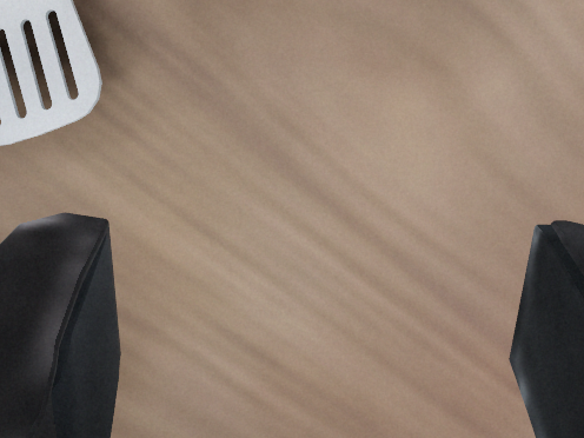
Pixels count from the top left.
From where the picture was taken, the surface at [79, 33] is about 18.7 centimeters away.
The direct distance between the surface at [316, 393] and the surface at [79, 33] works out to 13.9 centimeters.
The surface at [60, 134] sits 21.3 centimeters from the camera.
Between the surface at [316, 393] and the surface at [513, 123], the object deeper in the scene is the surface at [316, 393].
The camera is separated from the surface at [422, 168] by 22.0 centimeters.
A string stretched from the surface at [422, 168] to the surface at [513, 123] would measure 2.6 centimeters.
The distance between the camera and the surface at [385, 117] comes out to 21.2 centimeters.
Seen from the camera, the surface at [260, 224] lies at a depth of 23.0 centimeters.
